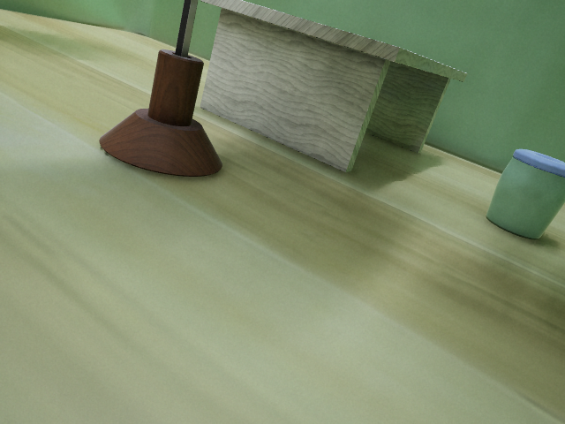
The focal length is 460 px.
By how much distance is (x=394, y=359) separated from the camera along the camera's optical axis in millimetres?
160

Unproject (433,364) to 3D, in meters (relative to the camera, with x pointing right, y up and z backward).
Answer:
(0.054, -0.054, -0.163)

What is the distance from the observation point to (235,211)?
0.237 m

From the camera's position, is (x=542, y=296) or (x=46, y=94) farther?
(x=46, y=94)

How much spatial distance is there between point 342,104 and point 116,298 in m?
0.260

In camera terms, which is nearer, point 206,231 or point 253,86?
point 206,231

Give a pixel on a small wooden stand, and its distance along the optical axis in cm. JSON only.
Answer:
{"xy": [319, 118], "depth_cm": 37.2}

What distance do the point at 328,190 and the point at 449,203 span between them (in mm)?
121

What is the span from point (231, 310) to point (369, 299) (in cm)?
6.4

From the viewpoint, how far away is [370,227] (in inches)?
10.72

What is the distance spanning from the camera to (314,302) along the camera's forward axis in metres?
0.179

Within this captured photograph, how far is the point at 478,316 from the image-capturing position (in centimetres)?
20.7

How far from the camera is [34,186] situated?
0.200 meters

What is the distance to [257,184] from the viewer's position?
28.5 cm

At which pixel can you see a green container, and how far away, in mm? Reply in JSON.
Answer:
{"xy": [529, 216], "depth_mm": 336}

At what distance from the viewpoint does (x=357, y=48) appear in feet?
1.085

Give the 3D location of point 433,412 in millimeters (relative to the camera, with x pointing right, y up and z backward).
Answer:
(46, -61, -140)

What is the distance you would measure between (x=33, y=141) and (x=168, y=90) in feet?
0.250
